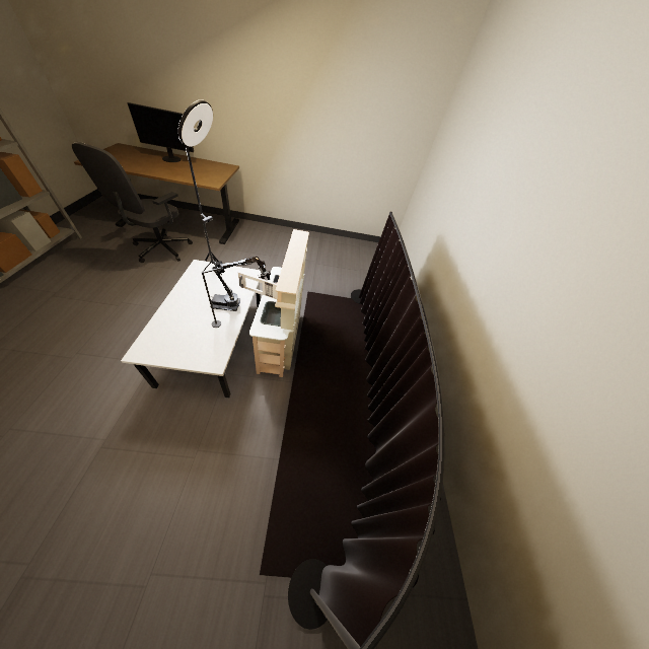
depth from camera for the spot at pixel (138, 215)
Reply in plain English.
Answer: About 2.58m from the camera.
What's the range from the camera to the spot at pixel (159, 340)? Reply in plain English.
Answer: Its depth is about 1.72m.
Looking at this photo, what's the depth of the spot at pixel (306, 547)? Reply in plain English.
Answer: Depth: 1.46m.
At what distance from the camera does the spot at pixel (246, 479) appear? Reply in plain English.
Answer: 1.64m, roughly.
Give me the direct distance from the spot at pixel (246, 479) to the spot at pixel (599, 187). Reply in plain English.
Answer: They're about 2.39m apart.
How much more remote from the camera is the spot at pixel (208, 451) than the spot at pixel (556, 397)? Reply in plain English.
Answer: It's 0.60m farther away.
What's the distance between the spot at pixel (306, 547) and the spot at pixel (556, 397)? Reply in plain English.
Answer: ~1.54m
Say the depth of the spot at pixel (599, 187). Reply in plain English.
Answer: The depth is 1.06m.
